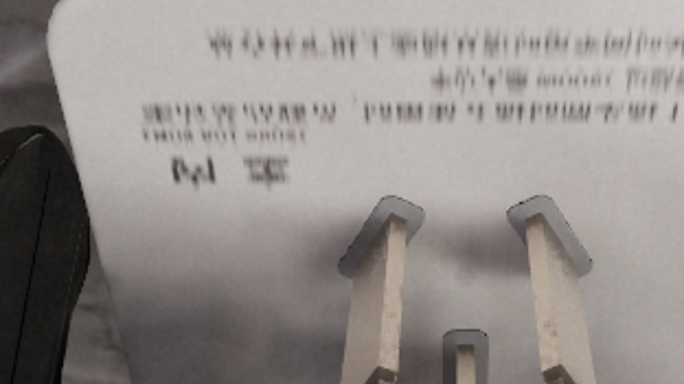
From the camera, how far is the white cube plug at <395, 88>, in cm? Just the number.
7.1
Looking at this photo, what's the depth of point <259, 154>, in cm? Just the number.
7.5
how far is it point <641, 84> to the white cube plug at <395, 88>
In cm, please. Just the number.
1.8
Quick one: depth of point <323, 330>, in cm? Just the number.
8.5
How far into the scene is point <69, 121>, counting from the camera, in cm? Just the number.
7.5
